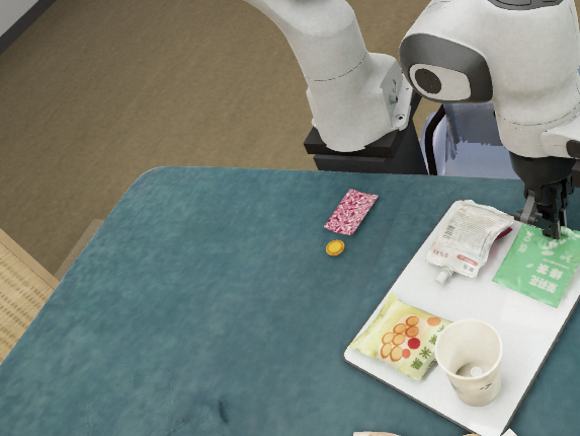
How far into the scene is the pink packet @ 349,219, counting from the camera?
~96.7 centimetres.
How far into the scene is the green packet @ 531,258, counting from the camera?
~78.3 centimetres.
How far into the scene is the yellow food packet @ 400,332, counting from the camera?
~76.1 centimetres.
